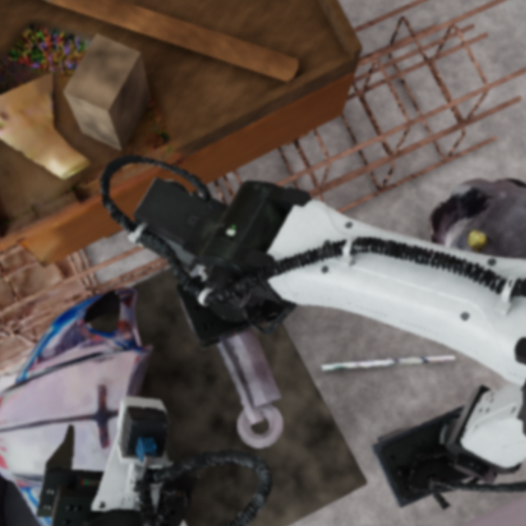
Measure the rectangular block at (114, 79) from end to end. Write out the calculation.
True span ≈ 10.7 cm
Opposite edges: (87, 135), (130, 48)
Span in pixels = √((130 - 87)² + (135 - 48)²) = 97 px
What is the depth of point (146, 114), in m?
0.68
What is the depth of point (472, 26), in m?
1.09
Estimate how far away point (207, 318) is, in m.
0.60
